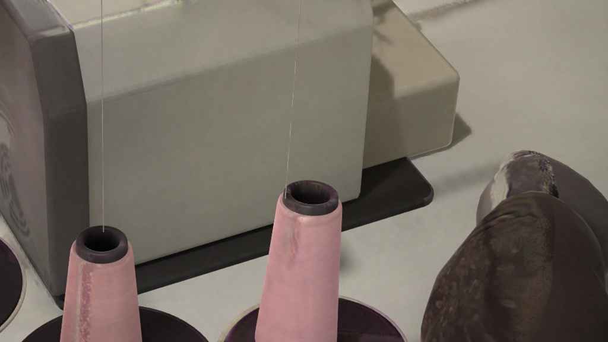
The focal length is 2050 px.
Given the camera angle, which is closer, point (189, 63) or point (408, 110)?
point (189, 63)

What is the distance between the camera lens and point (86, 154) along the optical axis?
135.7 cm

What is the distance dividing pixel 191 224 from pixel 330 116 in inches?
4.91

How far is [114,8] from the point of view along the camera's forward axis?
4.393 ft

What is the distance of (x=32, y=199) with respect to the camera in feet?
4.587

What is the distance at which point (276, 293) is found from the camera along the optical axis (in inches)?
47.00

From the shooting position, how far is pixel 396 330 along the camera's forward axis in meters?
1.255

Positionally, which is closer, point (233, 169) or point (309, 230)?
point (309, 230)

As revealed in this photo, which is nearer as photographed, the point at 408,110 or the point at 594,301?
the point at 594,301

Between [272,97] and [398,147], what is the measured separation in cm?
17.1

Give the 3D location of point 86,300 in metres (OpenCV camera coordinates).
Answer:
(-0.121, 0.072, 1.142)

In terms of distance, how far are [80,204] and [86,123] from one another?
2.57 inches

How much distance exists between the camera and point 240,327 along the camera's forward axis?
1.257 m

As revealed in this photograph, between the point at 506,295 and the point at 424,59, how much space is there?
0.957ft

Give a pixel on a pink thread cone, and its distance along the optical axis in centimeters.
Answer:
(310,294), 118.8 centimeters

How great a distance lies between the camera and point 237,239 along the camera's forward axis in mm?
1481

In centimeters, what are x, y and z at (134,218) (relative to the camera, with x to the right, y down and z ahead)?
(-11.7, 3.3, 141.9)

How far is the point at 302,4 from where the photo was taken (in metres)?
1.393
